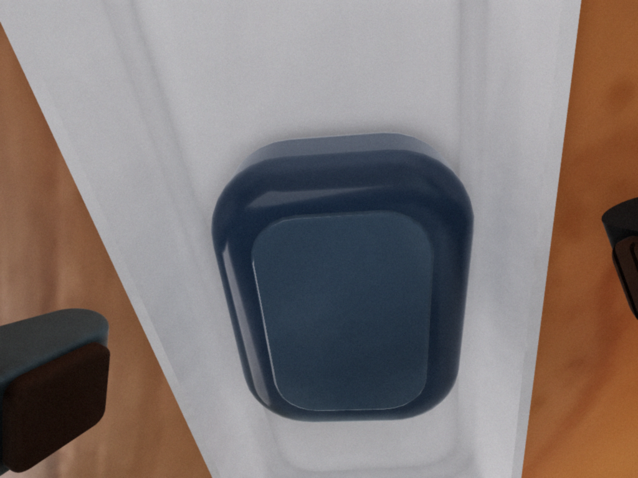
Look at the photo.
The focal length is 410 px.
Input: i need the depth for the small dark blue case @ 298,230
Report lengths in mm.
Output: 70 mm
Input: Between the small dark blue case @ 298,230 and the point at 364,58, how far is it, in mm?
Output: 36 mm
Input: Now find how far the point at 182,149 is from the point at 256,228. Report lengths in mm.
Output: 32 mm
Input: Give me the depth of the point at 129,134. Report lengths in mm.
Output: 78 mm
Input: How far is the point at 256,228 from me, looking through this camera, in mm?
Output: 70 mm
